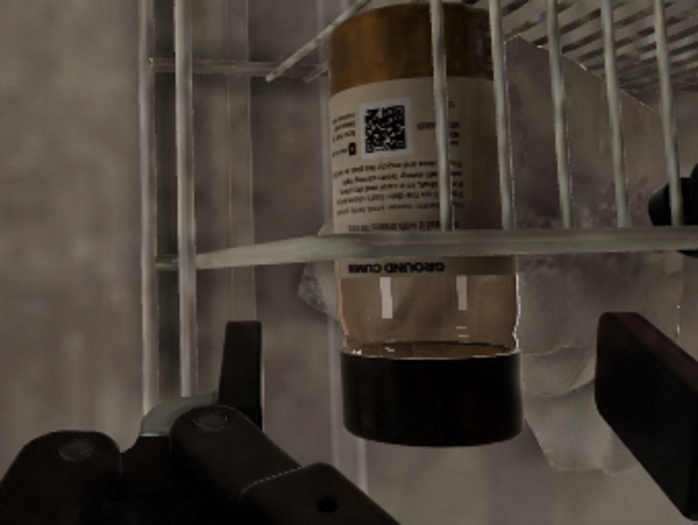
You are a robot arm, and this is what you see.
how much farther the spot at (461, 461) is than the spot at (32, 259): 0.053 meters
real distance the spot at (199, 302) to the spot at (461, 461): 0.109 meters
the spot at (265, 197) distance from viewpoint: 0.278 meters
